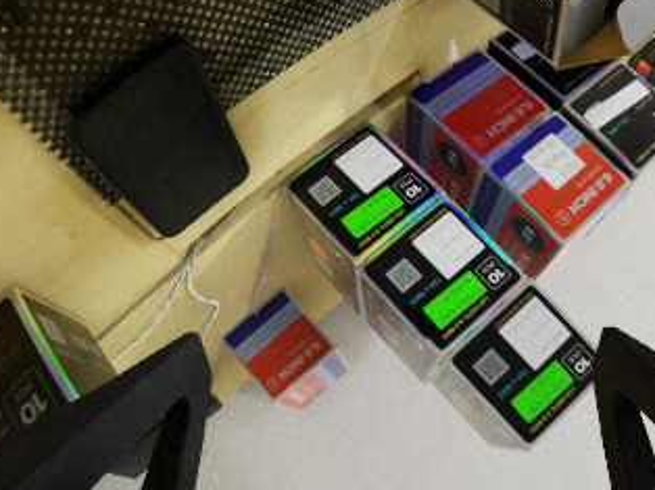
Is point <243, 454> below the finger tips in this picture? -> yes
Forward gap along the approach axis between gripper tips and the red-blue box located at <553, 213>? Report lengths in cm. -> 30.1
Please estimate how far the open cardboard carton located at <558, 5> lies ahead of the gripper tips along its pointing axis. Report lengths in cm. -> 24.7
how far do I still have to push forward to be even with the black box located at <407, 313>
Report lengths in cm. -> 23.3
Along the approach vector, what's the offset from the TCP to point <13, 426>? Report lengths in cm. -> 6.7
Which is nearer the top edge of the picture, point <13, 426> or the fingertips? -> the fingertips
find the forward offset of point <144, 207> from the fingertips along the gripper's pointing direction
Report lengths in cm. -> 18.7
